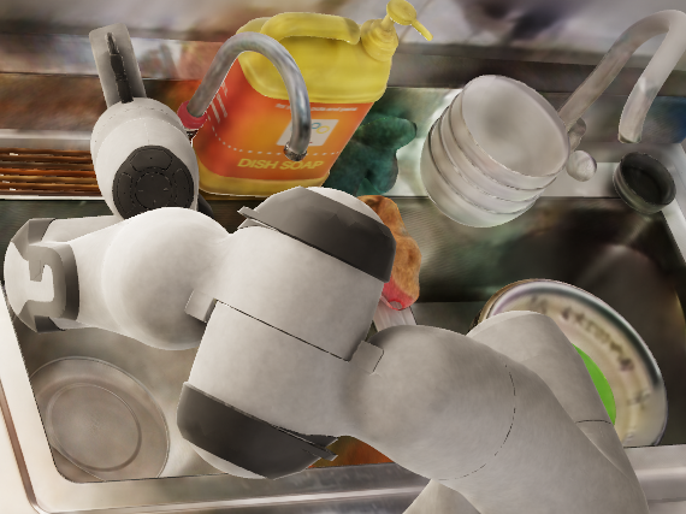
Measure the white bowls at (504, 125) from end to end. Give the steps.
Actual span: about 13.5 cm
Edge pixels: (465, 86), (555, 176)
Span in pixels = sqrt((555 - 465)^2 + (176 - 86)^2) = 127 px
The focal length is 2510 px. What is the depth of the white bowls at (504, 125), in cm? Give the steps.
Depth = focal length * actual span / span in pixels = 2510 * 13.5 / 127 = 266.8 cm
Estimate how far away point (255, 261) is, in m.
1.806
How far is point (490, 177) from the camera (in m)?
2.575
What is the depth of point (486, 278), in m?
2.874
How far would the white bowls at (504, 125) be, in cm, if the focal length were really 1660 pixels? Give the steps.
Depth = focal length * actual span / span in pixels = 1660 * 13.5 / 127 = 176.5 cm
